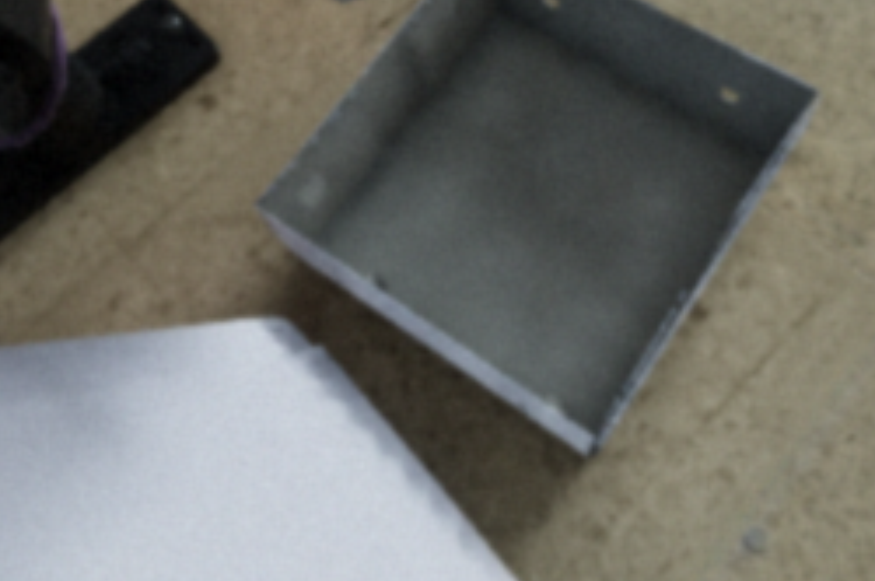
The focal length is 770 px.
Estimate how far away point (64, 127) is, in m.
0.445
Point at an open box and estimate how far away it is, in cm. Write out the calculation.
Location: (491, 201)
Edge pixels: (371, 60), (710, 277)
Apparent size = sqrt((710 - 371)**2 + (277 - 60)**2) = 403 px
Real size ~ 21.8 cm
Depth = focal length * real size / apparent size = 770 * 21.8 / 403 = 41.7 cm
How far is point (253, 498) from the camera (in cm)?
27.5
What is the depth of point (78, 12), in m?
0.519
